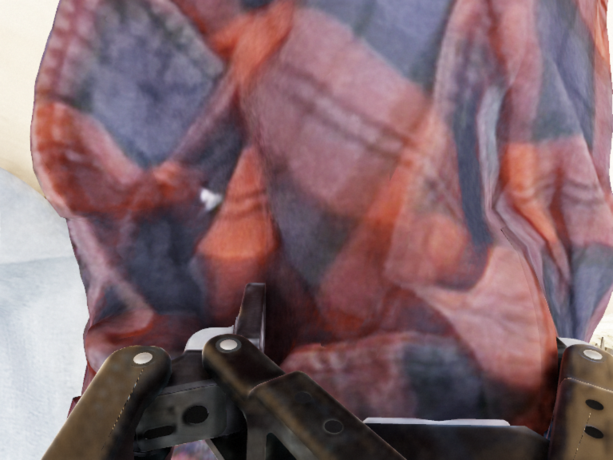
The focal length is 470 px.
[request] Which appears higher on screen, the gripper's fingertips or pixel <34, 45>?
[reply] Pixel <34, 45> is higher in the photo.
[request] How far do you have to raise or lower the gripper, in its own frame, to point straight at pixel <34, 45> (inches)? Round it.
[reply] Shift 4 in up.
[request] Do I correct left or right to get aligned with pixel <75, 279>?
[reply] Easy: left.
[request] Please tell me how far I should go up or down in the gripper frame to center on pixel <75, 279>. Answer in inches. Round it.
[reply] It's 1 in down.
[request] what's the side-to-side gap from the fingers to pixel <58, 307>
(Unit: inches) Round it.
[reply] 6 in to the left.
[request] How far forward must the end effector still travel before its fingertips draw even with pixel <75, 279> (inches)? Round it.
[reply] Roughly 3 in ahead of the tips.
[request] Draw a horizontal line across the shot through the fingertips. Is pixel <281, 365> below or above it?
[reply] In the shot, pixel <281, 365> is below the fingertips.
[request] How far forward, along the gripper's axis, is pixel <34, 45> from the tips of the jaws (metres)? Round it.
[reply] Still 0.11 m.
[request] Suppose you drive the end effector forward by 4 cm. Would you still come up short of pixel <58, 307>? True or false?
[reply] true
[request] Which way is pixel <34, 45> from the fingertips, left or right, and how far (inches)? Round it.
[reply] About 6 in to the left, I think.
